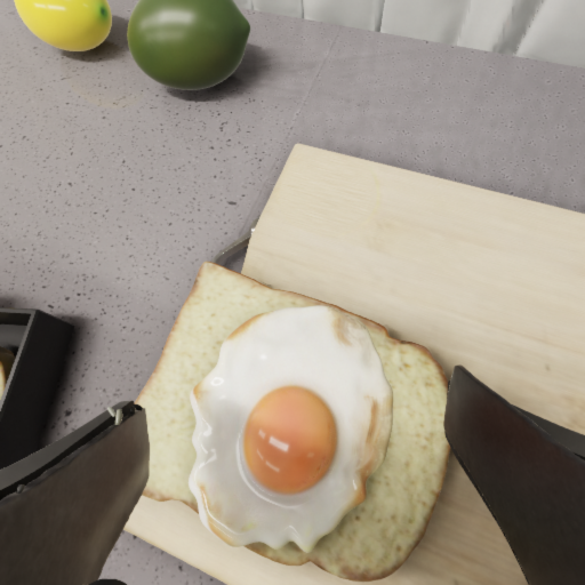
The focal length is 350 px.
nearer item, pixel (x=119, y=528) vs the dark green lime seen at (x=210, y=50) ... pixel (x=119, y=528)
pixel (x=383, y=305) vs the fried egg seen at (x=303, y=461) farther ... pixel (x=383, y=305)
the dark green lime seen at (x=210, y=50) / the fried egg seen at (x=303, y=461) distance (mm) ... 256
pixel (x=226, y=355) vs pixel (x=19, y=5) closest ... pixel (x=226, y=355)
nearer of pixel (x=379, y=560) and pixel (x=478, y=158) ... pixel (x=379, y=560)
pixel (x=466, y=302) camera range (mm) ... 186
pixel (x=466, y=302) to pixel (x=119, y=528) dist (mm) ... 176
